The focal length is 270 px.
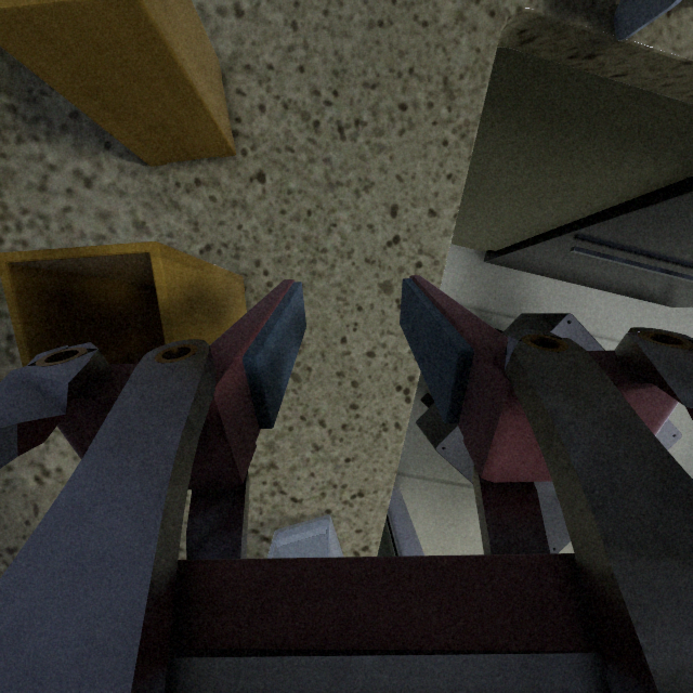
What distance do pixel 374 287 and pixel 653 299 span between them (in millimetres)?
1521

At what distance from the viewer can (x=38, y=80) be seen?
0.825 ft

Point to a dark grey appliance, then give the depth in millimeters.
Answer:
(607,253), 786 millimeters

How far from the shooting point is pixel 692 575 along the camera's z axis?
1.6cm

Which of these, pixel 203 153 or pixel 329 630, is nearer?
pixel 329 630

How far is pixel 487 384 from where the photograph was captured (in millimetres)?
47

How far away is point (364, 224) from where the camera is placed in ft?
0.925

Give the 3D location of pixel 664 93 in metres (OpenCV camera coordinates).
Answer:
(0.375, -0.299, 0.314)

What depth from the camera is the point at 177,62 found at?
0.167 metres

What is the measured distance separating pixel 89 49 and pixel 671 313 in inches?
74.95

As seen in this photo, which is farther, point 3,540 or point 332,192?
point 3,540

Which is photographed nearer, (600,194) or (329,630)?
(329,630)

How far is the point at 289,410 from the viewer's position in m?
0.304

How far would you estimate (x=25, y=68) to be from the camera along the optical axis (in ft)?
0.819

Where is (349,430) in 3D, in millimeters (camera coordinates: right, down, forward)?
(3, 98, 310)

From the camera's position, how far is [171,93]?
0.188 metres

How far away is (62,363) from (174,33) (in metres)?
0.245

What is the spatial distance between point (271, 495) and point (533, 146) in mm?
696
